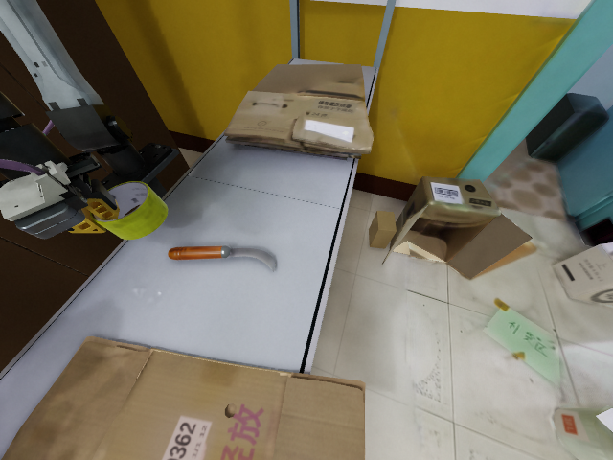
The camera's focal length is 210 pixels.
Compare the depth of the green paper note at (x=530, y=349) and the curved knife at (x=222, y=249); which is closer to the camera? Reply in plain English.
Answer: The closer one is the curved knife.
Compare the depth of the spot at (x=231, y=260) and the brown cardboard box at (x=450, y=224); which is closer to the camera? Reply in plain English.
Answer: The closer one is the spot at (x=231, y=260).
Compare the depth of the yellow-green packing tape roll at (x=138, y=220) and the spot at (x=465, y=271); which is closer to the camera? Reply in plain English.
Answer: The closer one is the yellow-green packing tape roll at (x=138, y=220).
Compare the depth of the spot at (x=438, y=383) and the spot at (x=374, y=242); which is closer to the camera? Reply in plain English.
Answer: The closer one is the spot at (x=438, y=383).
Compare the depth of the small cardboard box at (x=380, y=239) and the spot at (x=417, y=337); which is closer to the camera? Reply in plain English.
Answer: The closer one is the spot at (x=417, y=337).
How far from the camera would you say the spot at (x=463, y=224) is? No need to be exact. Reply in plain English.
Answer: Roughly 112 centimetres from the viewpoint.
Depth to the spot at (x=548, y=334), please. No need to be exact. Reply in plain English.
Answer: Looks like 102 centimetres.
What's the 3D distance the spot at (x=374, y=242) to the green paper note at (x=530, y=349)? No need to be exact. Reply in plain English.
Answer: I get 86 centimetres.
